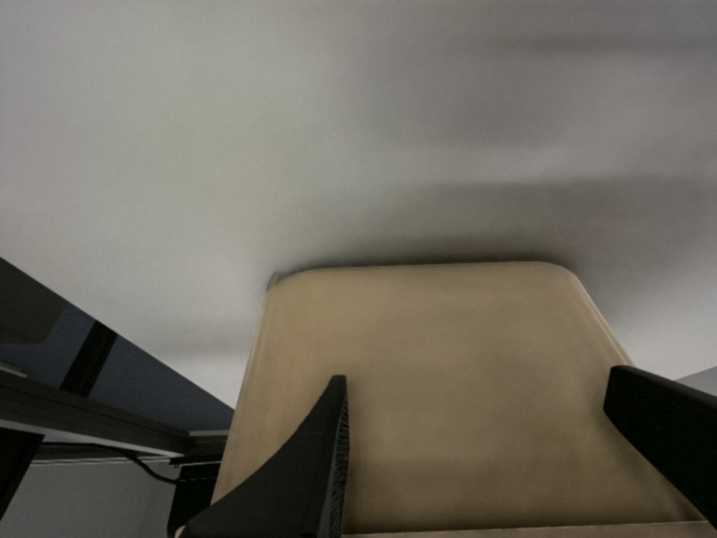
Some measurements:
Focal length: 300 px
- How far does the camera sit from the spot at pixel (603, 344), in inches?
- roughly 5.8 in
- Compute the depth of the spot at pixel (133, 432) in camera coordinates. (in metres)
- roughly 0.397 m
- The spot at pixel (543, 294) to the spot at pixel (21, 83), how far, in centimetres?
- roughly 23.5 cm
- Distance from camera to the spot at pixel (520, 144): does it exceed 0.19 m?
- no
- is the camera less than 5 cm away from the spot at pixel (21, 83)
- no
